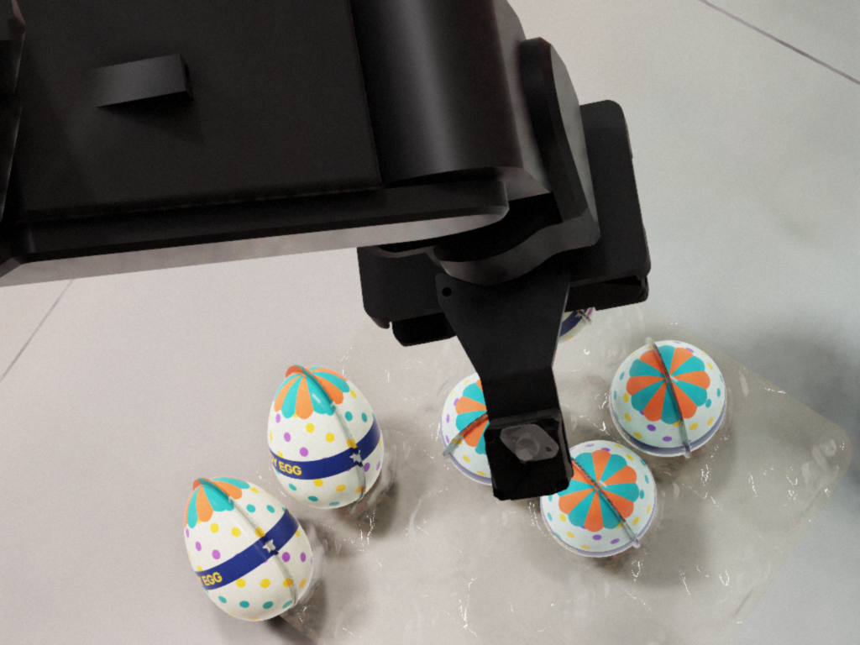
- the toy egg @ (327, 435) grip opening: 4.9 centimetres
